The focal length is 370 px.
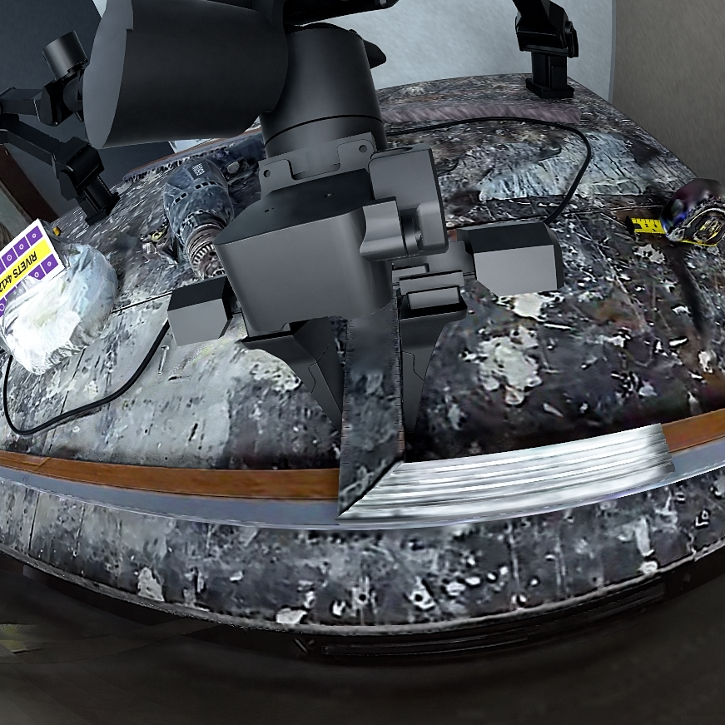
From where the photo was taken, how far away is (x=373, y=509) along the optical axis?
0.157 metres

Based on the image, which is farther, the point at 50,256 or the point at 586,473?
the point at 50,256

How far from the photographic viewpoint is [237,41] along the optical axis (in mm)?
83

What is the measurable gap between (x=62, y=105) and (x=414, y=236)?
64.9 centimetres

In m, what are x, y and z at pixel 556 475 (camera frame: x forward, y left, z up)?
(0.146, -0.086, -0.051)

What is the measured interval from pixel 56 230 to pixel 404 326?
0.870m

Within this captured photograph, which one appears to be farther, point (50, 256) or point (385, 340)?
point (50, 256)

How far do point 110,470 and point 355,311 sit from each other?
23.9 centimetres

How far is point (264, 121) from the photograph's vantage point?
136mm

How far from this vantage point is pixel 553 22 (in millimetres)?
296

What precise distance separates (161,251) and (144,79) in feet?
1.133

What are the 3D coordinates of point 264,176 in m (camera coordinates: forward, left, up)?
(0.134, 0.039, 0.075)

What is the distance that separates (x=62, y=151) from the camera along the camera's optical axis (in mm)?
430

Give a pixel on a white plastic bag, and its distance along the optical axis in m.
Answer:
[29,318], 0.295 m

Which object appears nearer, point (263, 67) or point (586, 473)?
point (263, 67)

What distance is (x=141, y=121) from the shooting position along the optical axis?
82mm

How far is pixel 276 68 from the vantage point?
99 mm

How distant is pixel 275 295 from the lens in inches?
4.03

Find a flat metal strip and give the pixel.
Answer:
(384, 500)
